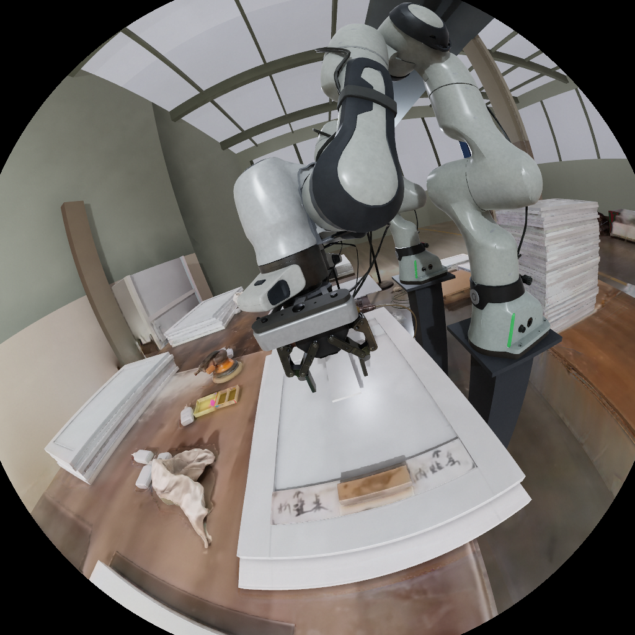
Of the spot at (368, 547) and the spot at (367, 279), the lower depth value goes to the spot at (368, 547).
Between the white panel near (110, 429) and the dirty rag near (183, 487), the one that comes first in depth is the dirty rag.
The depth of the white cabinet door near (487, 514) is 6.6 inches.
